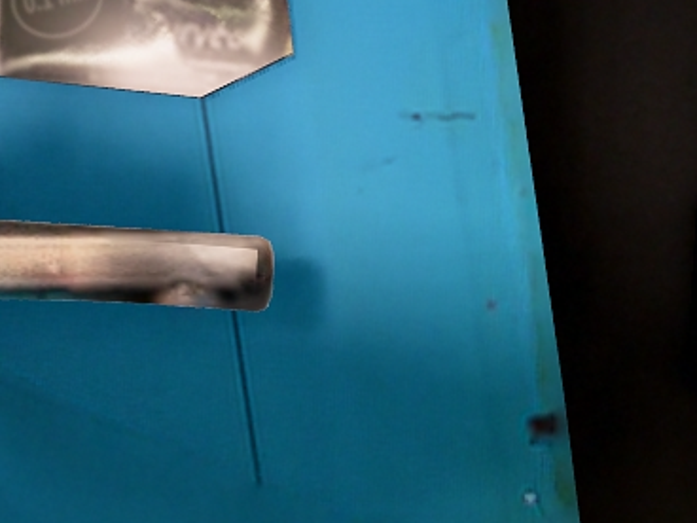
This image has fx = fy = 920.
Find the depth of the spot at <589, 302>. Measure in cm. 68.6 cm
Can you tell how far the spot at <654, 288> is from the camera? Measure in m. 0.683 m
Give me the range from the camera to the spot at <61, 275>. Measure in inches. 6.0 in
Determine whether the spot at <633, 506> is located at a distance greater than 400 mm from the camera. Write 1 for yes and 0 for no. 1
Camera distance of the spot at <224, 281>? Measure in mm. 151 mm
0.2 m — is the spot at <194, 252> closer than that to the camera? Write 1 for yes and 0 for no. 1
